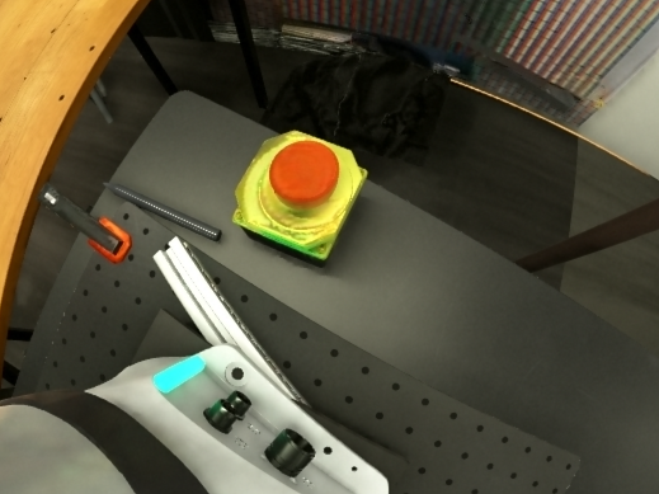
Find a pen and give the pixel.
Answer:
(199,225)

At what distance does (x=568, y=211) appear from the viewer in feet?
4.061

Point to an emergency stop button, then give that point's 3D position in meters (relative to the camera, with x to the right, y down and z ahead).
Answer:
[292,172], at (-0.021, -0.042, 0.208)

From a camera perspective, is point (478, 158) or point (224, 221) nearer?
point (224, 221)

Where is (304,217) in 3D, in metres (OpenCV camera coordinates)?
(-0.016, -0.018, 0.228)

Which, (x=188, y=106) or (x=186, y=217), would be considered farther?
(x=188, y=106)

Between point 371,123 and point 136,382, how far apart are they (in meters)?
1.203

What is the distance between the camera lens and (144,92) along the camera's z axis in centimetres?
138.7

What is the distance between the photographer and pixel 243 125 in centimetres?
32.6

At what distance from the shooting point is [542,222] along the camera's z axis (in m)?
1.229

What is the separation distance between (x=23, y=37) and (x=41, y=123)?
0.246m

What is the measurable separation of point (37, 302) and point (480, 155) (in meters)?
1.868

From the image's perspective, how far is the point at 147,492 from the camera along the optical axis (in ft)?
0.320

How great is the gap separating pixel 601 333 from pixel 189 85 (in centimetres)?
158.2

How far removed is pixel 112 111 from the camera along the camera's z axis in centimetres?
137.3

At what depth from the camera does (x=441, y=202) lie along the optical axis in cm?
125.1

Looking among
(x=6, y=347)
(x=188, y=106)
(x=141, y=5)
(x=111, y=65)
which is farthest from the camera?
(x=111, y=65)

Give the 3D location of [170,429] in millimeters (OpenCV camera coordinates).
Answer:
(-73, 80, 142)

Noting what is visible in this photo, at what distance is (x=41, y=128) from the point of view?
35.7cm
